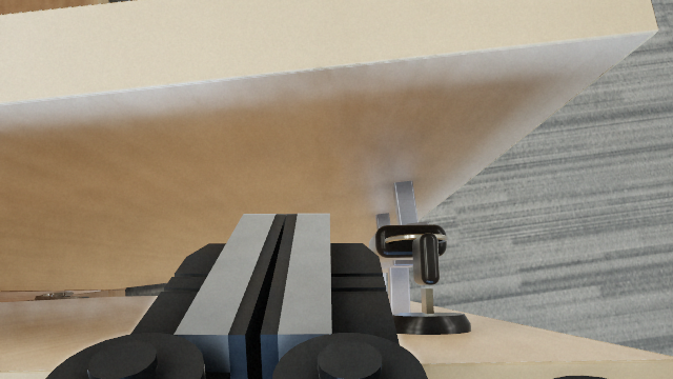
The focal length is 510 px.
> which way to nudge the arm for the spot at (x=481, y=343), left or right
right
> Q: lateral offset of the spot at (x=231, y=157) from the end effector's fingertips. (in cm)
left: 2.2 cm
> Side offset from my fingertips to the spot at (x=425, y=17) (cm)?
right: 2.4 cm
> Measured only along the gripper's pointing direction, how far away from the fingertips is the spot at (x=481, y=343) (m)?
0.025 m
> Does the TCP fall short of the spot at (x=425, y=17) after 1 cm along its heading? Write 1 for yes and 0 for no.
1
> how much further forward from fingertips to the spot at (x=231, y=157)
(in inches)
2.8 in
